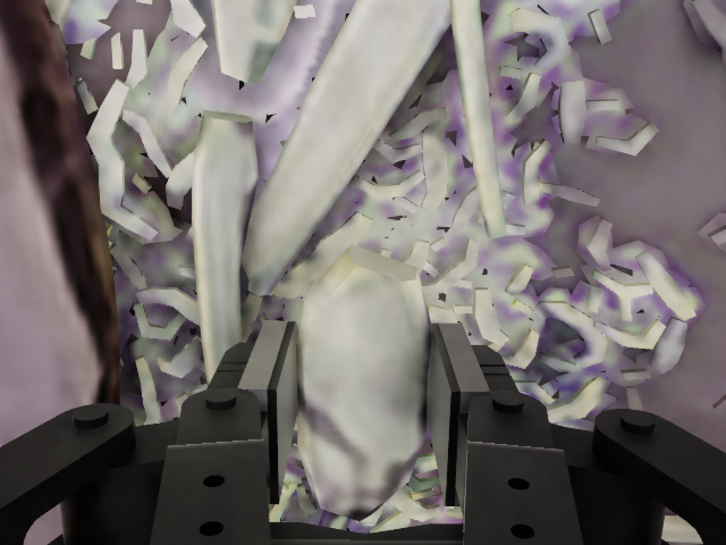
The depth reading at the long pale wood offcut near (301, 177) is 0.160 m.
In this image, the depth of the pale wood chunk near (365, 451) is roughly 0.159 m.
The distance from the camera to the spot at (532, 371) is 0.198 m.
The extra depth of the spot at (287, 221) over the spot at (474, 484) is 0.083 m.
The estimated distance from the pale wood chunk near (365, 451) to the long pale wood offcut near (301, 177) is 0.062 m.
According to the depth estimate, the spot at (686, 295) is 0.171 m from the camera.
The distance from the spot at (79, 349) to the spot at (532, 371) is 0.116 m.
